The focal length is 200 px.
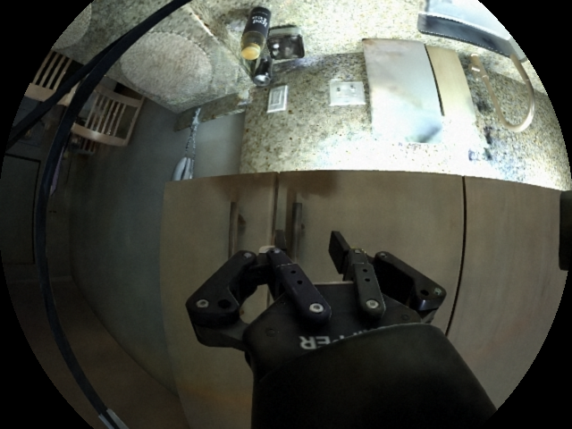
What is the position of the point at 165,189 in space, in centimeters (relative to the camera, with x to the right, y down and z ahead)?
(-26.0, -5.3, 37.2)

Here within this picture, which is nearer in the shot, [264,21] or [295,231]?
[295,231]

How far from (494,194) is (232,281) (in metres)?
0.341

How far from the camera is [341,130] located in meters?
0.554

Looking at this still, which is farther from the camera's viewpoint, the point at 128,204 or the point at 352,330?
the point at 128,204

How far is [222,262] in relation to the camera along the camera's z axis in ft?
1.003

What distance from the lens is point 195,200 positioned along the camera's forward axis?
1.105 ft

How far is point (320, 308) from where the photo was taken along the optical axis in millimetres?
71

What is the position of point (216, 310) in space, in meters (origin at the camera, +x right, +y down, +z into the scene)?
(-0.028, 0.039, 0.071)

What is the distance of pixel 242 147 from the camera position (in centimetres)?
66.9

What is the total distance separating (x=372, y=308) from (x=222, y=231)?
27.5cm

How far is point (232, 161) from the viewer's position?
70.9 centimetres

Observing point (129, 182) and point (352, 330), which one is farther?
point (129, 182)

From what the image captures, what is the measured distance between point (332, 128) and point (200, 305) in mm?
607

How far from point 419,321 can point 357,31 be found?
31.31 inches

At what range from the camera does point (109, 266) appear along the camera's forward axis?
1086 millimetres

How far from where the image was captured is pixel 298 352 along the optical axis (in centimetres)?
5.8

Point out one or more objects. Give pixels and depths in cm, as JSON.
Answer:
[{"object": "food container", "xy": [290, 42], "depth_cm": 48.1}, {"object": "small black cylinder", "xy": [260, 78], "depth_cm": 61.2}, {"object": "chair", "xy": [111, 94], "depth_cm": 77.6}, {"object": "round woven mat", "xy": [173, 61], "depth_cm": 47.0}, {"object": "wooden board", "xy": [451, 73], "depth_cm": 38.5}, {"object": "dark bottle", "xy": [257, 37], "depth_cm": 36.8}]
